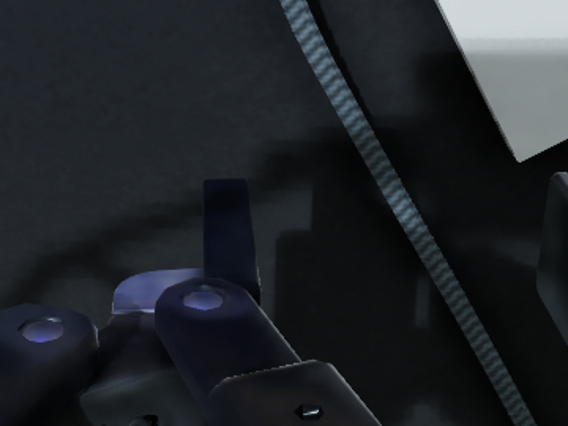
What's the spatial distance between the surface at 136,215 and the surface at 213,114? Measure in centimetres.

2.9 cm.

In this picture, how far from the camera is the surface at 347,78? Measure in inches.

8.9 in.

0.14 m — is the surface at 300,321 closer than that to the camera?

No.

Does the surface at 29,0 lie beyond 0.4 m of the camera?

No.

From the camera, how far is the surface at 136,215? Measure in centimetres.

23.5 cm.

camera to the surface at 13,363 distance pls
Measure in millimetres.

111 mm.

